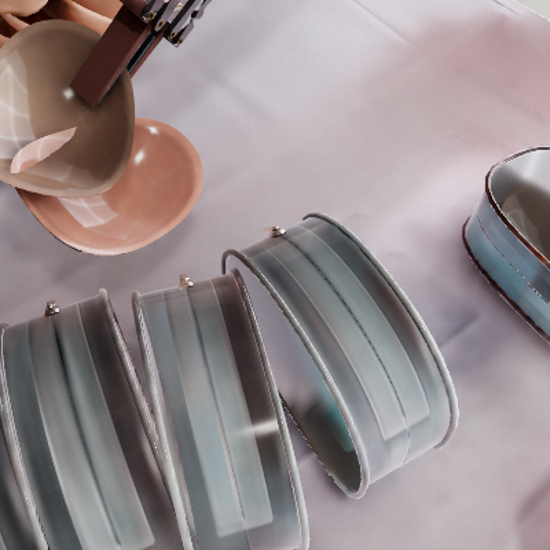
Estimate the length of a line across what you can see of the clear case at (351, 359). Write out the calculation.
Actual size ≈ 15.2 cm
Edge pixels: (272, 227), (411, 458)
Size in the image = √((411 − 272)² + (458 − 227)²) = 270 px
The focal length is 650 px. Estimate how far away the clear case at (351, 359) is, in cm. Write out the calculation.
Depth = focal length × actual size ÷ size in the image = 650 × 15.2 ÷ 270 = 36.6 cm
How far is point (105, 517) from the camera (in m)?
0.295
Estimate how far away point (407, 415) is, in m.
0.335
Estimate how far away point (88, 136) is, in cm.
43.3
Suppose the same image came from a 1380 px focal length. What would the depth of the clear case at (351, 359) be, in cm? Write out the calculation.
Depth = focal length × actual size ÷ size in the image = 1380 × 15.2 ÷ 270 = 77.7 cm
